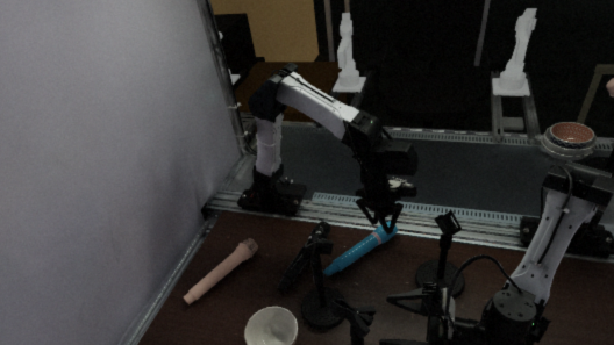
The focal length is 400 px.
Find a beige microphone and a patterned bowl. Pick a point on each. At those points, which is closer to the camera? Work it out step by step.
Beige microphone: pixel (209, 279), depth ≈ 102.0 cm
Patterned bowl: pixel (575, 138), depth ≈ 122.6 cm
Compare the depths: 102.0 < 122.6
Closer to the camera: beige microphone
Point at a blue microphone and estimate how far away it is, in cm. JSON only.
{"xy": [376, 235], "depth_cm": 104.6}
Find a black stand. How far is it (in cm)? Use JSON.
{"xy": [321, 316], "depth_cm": 91.3}
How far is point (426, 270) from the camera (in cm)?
96.9
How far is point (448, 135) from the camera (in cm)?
139.8
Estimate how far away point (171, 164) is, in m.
1.103
